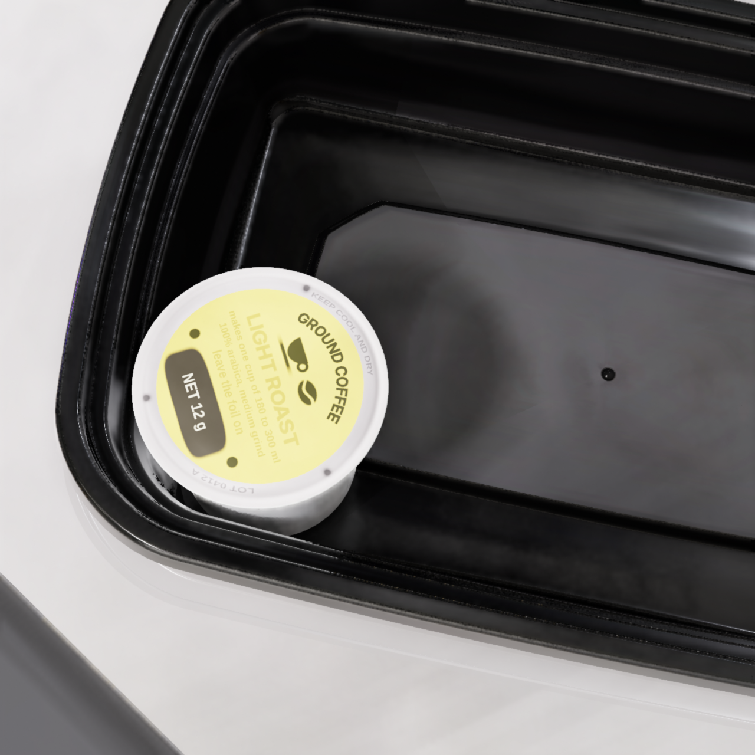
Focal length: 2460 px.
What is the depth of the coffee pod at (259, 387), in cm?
50.6
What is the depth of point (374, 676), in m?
0.519
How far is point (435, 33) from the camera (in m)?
0.541
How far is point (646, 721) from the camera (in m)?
0.519
